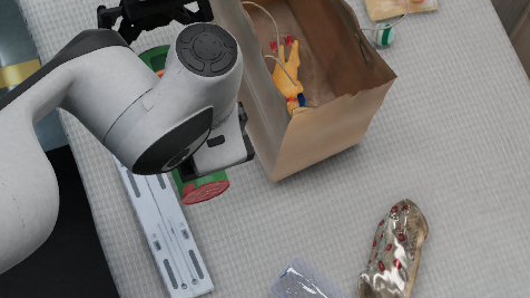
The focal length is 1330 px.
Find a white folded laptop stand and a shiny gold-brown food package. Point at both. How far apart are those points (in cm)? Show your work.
White folded laptop stand: at (149, 204), depth ≈ 194.9 cm
Shiny gold-brown food package: at (390, 277), depth ≈ 192.2 cm
Gap in the image plane ≈ 36.7 cm
Depth gap = 194.9 − 192.2 = 2.7 cm
Total distance = √(gap in the image plane² + depth gap²) = √(36.7² + 2.7²) = 36.8 cm
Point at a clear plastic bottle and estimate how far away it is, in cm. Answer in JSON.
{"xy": [304, 282], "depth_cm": 188.6}
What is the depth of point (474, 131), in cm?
210.3
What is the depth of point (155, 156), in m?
1.431
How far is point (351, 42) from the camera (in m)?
1.914
